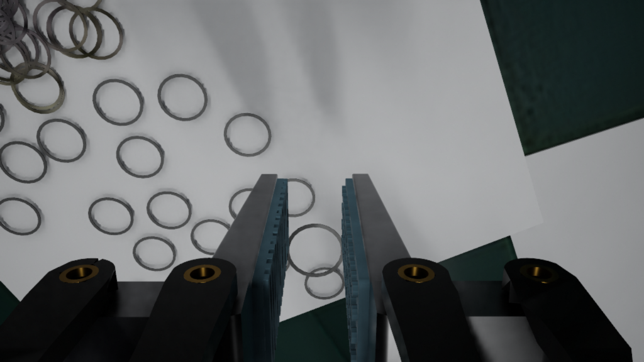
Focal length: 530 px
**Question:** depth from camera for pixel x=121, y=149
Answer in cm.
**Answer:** Approximately 20 centimetres.

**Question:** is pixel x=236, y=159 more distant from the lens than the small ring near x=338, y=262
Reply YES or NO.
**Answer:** YES.

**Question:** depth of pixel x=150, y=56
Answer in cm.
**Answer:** It's roughly 19 centimetres from the lens.

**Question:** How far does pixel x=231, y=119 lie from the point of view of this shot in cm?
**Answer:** Looks like 20 centimetres.

